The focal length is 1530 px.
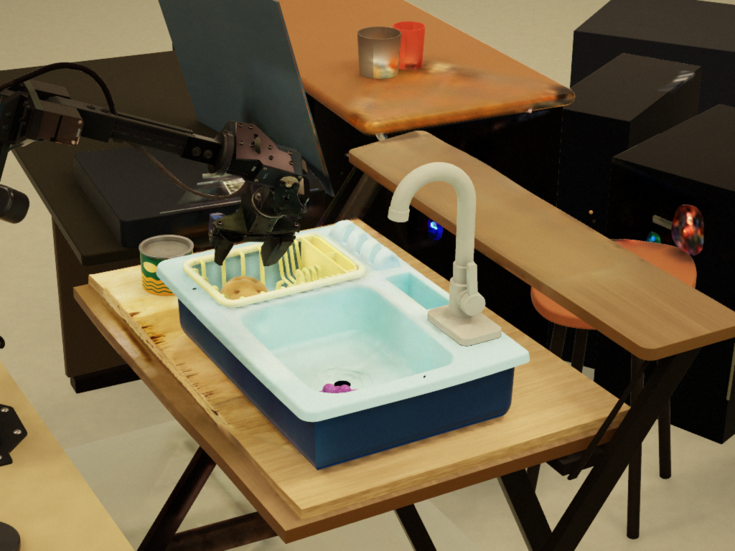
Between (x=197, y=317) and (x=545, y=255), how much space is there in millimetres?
405

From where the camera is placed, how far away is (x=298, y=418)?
4.922 ft

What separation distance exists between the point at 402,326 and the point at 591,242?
10.87 inches

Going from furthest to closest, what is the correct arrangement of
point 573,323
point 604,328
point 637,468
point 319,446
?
point 637,468, point 573,323, point 604,328, point 319,446

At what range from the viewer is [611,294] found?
5.433 feet

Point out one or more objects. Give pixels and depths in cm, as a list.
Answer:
- gray-brown cup [372, 56]: 269.4 cm
- gray faucet [459, 298]: 159.3 cm
- yellow dish rack [319, 271]: 175.3 cm
- blue sink [413, 384]: 150.0 cm

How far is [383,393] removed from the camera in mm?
1483

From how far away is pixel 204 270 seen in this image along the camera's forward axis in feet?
5.703

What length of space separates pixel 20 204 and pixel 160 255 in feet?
1.838

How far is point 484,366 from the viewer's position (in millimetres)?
1535

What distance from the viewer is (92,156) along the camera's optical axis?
2.416 metres

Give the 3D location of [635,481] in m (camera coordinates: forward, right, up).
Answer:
(2.653, 0.466, -0.359)

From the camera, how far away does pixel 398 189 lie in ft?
5.011

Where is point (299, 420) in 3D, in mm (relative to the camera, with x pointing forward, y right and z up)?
(1498, -67, -142)

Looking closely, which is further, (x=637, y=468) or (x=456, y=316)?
(x=637, y=468)

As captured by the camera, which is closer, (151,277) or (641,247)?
(151,277)

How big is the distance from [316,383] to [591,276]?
332 millimetres

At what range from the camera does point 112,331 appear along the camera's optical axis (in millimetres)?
1799
